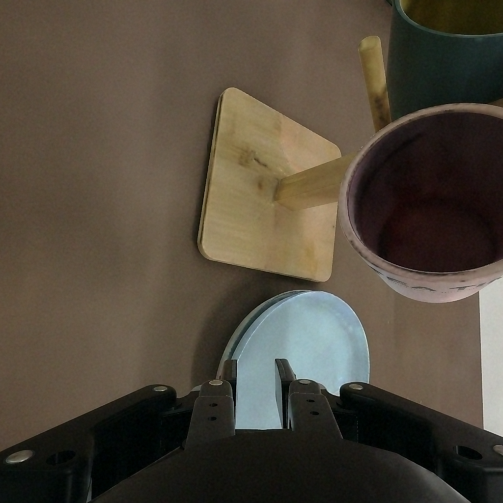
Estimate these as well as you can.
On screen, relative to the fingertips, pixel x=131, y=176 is higher.
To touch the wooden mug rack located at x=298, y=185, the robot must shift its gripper 0.04 meters right, 0.13 meters up and 0.10 meters forward.
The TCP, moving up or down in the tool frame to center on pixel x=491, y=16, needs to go 0.21 meters up.
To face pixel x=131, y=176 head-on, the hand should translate 0.09 meters left and 0.13 meters up.
